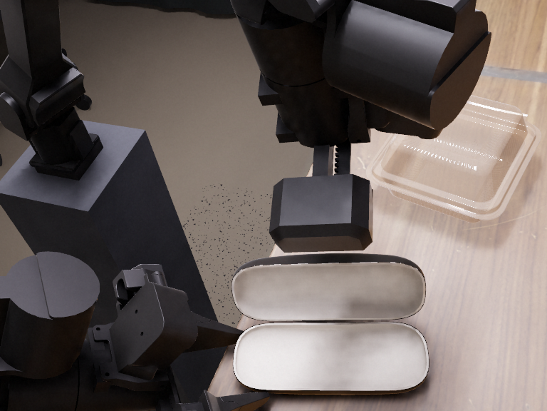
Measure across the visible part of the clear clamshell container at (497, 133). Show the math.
True size ≈ 12.5 cm
Edges: (423, 206), (490, 99)
Size in the image = sqrt((490 - 423)^2 + (206 - 99)^2) = 126 px
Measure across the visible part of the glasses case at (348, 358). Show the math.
True size ≈ 16.6 cm
Edges: (233, 358), (429, 358)
Size in the image = 429 - 233 = 196 px
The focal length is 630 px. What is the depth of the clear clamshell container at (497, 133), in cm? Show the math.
Distance = focal length * true size / size in the image = 630 * 12.5 / 126 = 62.5 cm
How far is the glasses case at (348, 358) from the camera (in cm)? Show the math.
Distance = focal length * true size / size in the image = 630 * 16.6 / 196 = 53.4 cm
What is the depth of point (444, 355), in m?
0.538
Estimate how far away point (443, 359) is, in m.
0.536
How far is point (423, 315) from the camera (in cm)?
56.7
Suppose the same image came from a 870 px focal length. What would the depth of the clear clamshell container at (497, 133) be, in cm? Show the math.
Distance = focal length * true size / size in the image = 870 * 12.5 / 126 = 86.3 cm
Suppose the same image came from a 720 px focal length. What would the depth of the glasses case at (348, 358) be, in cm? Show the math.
Distance = focal length * true size / size in the image = 720 * 16.6 / 196 = 61.0 cm
